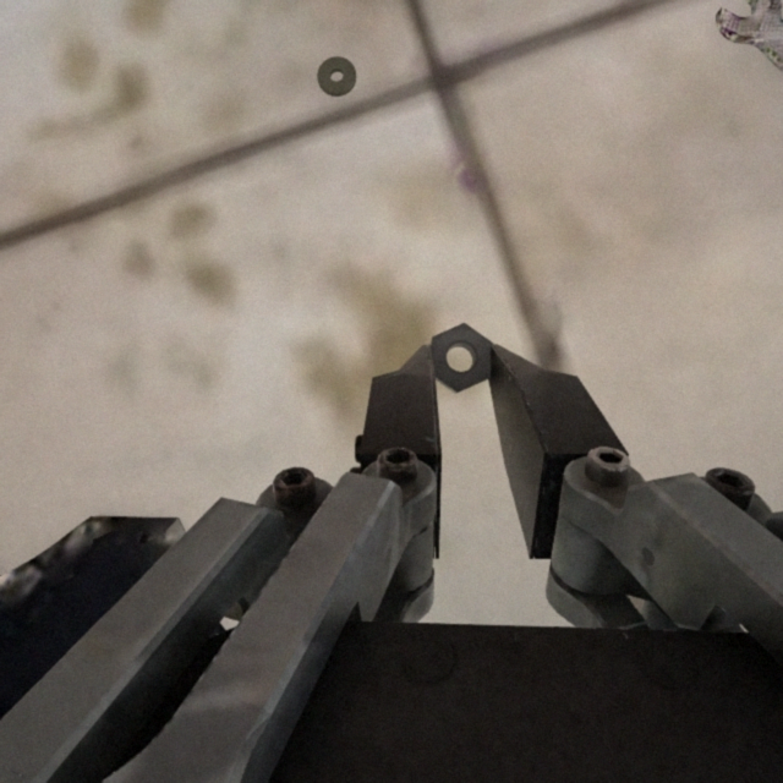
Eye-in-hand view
To face the washer head-on, the hand should translate 5.0 cm left and 7.0 cm up.
Ignoring sideways offset, the washer is ahead of the fingertips along the tool axis by 12.0 cm.
